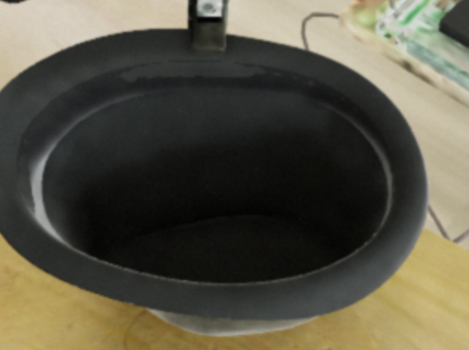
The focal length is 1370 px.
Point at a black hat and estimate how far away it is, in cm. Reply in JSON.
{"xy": [313, 184], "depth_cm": 93.4}
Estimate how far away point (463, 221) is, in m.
2.064
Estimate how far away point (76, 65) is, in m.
0.886
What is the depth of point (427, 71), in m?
1.330
